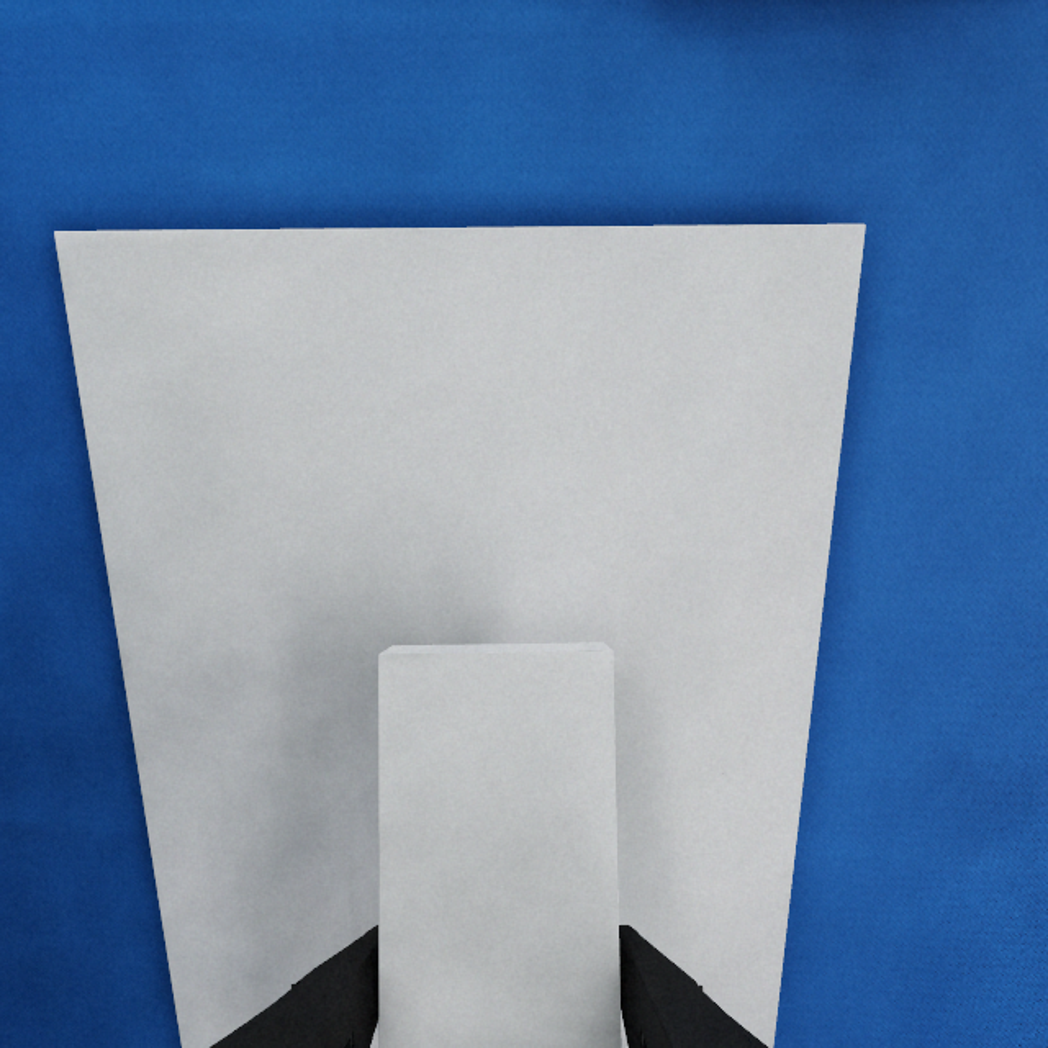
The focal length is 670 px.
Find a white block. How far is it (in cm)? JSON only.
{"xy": [531, 891], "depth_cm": 15.2}
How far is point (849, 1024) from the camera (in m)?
0.259
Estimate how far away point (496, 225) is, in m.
0.197
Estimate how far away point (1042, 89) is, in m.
0.181
